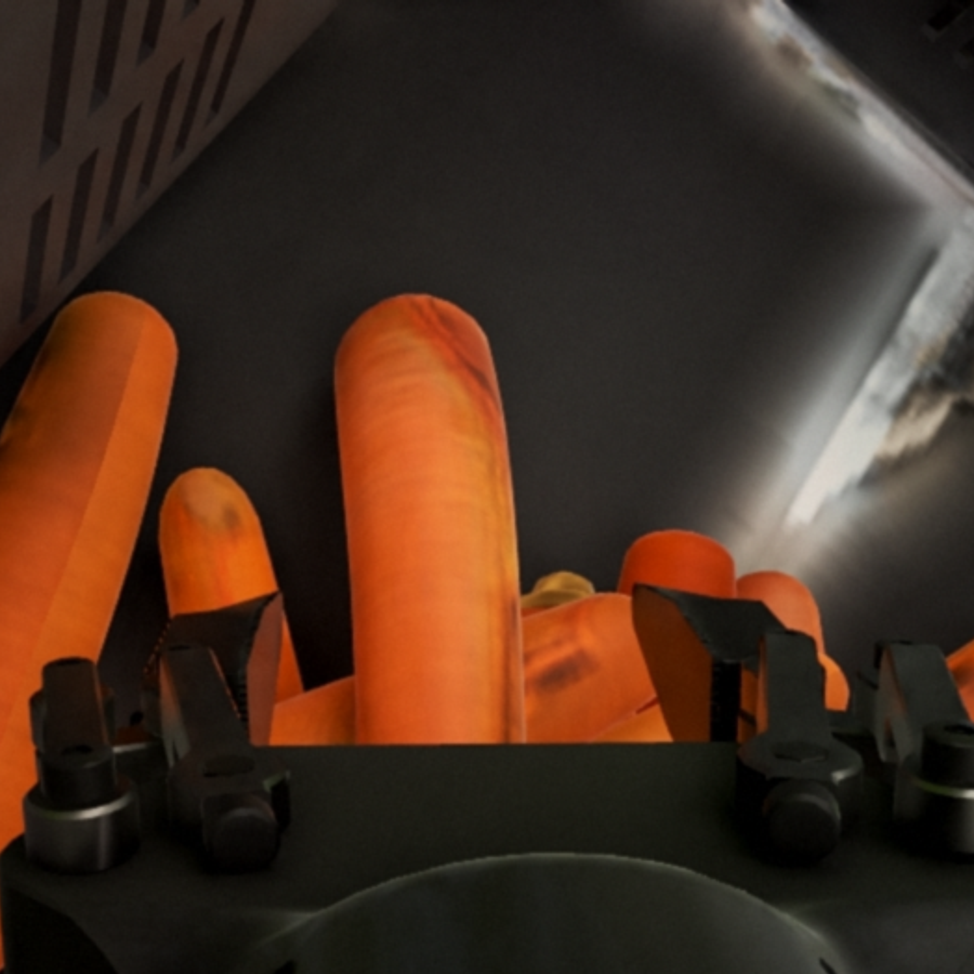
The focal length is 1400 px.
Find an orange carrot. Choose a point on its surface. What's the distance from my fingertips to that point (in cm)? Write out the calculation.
Where the fingertips would meet: pixel (456, 604), depth ~ 23.9 cm
Orange carrot: pixel (445, 383), depth ~ 29.0 cm
Ahead = object depth - fingertip depth = 29.0 - 23.9 = 5.1 cm
Right of the fingertips ~ 0.0 cm
Down from the fingertips ~ -4.3 cm
Total distance = sqrt(ahead**2 + right**2 + down**2) = sqrt(5.1**2 + 0.0**2 + (-4.3)**2) = 6.7 cm
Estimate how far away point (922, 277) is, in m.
0.41
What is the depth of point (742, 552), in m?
0.37
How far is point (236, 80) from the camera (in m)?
0.33
